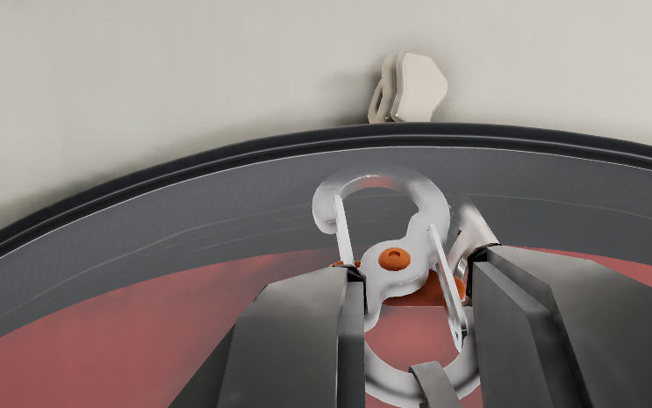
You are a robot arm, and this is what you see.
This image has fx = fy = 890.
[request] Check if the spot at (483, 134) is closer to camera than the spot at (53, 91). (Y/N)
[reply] Y.
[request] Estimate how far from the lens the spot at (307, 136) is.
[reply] 0.099 metres.
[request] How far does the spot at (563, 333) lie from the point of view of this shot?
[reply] 0.045 metres.
